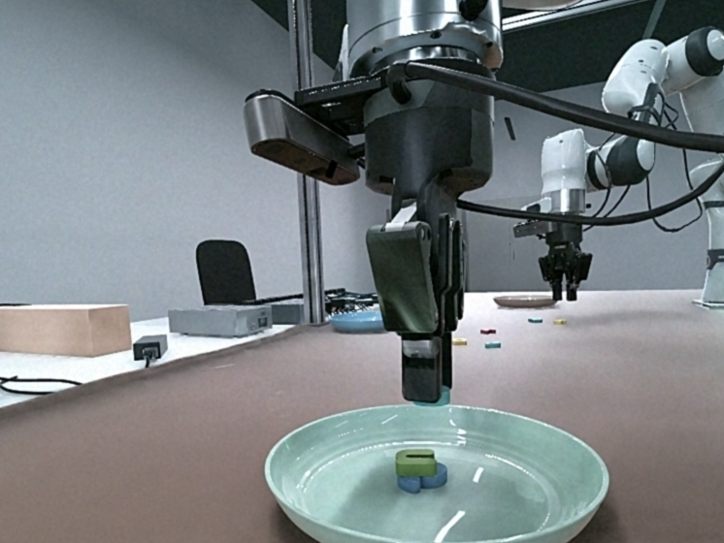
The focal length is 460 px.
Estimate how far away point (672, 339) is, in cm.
78.6
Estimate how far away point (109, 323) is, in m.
0.908
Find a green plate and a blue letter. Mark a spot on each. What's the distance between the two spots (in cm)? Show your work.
Green plate: pixel (510, 493), depth ≈ 27.8 cm
Blue letter: pixel (414, 487), depth ≈ 27.9 cm
Difference in the image plane ≈ 5.8 cm
Depth difference = 27.9 − 27.8 = 0.1 cm
Straight-line distance = √(difference in the image plane² + depth difference²) = √(5.8² + 0.1²) = 5.8 cm
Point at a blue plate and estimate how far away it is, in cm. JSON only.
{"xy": [354, 319], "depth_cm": 117.8}
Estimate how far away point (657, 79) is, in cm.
104.7
